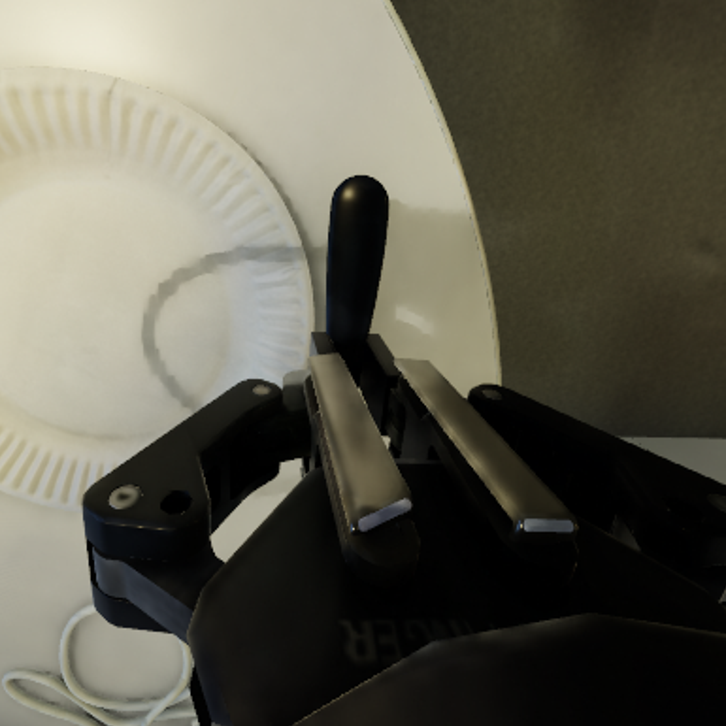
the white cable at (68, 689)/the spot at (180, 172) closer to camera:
the spot at (180, 172)
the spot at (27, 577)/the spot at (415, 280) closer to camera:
the spot at (415, 280)
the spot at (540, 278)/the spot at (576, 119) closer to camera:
the spot at (576, 119)
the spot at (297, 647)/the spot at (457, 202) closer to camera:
the spot at (297, 647)
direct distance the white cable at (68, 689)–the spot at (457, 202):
417 mm
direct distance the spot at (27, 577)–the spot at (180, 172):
280 mm
